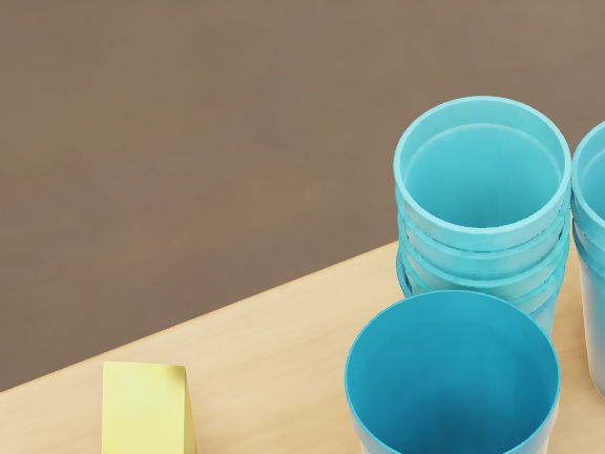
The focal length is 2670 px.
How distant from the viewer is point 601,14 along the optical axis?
108.15 inches

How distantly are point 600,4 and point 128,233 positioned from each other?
556mm

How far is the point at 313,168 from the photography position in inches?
103.79

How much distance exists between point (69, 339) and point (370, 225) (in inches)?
12.35

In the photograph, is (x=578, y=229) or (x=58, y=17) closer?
(x=578, y=229)

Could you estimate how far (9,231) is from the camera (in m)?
2.603

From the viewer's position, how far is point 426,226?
1.132 metres

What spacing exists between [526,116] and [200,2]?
5.402ft

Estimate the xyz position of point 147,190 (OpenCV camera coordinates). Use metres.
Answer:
(-0.153, -0.036, 2.628)

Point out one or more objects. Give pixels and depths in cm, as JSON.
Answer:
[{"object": "blue cup", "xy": [493, 198], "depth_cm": 120.6}]

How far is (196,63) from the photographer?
272.9 cm

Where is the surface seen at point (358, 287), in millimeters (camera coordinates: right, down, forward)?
(28, 30, 1335)

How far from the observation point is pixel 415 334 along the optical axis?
3.808ft

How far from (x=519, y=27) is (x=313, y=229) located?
1.092 feet

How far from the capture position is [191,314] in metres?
2.532

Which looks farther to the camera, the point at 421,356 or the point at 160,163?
the point at 160,163

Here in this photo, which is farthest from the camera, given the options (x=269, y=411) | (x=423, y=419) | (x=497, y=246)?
(x=269, y=411)

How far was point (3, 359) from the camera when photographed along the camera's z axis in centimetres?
250.8
